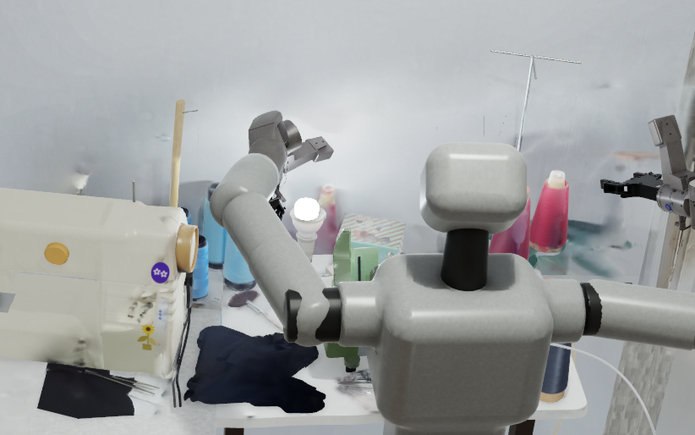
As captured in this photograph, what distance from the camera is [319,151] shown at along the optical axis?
276.0 centimetres

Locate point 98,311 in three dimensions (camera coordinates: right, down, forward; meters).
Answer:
(-0.459, 0.174, 2.556)

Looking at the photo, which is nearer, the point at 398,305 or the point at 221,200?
the point at 398,305

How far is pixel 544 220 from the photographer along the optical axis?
283.4 cm

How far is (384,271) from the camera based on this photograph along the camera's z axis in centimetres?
215.4

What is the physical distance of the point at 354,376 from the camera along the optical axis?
2.655 metres

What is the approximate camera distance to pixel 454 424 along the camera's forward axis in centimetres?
216.2

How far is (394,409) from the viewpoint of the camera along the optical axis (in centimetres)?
213.1

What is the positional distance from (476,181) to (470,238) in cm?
11.0

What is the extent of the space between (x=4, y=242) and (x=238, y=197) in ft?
1.659

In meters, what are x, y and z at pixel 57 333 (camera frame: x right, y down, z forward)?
(-0.543, 0.216, 2.598)

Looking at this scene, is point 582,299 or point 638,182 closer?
point 582,299

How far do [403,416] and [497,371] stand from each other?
0.160m

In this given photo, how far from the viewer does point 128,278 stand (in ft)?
8.287

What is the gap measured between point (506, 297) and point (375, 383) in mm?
247

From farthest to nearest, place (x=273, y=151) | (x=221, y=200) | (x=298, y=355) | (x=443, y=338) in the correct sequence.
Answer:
1. (x=298, y=355)
2. (x=273, y=151)
3. (x=221, y=200)
4. (x=443, y=338)

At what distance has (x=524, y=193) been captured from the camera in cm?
202.3
